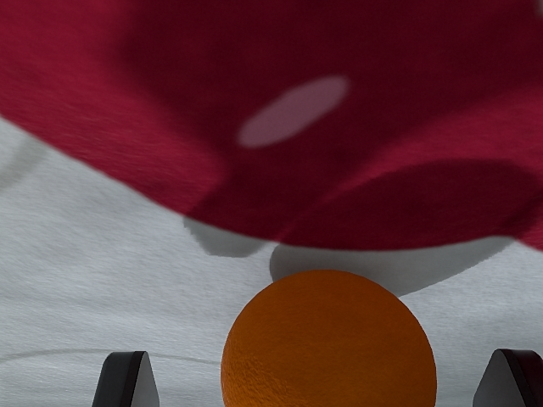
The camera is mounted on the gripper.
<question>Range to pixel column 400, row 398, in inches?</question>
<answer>3.3in</answer>
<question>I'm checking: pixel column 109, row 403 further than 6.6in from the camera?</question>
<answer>no</answer>
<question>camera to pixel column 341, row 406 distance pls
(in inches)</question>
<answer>3.2in</answer>
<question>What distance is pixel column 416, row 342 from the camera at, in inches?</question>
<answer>3.6in</answer>
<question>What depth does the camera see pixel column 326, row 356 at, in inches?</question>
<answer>3.3in</answer>
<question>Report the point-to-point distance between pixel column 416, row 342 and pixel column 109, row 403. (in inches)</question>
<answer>2.1in</answer>
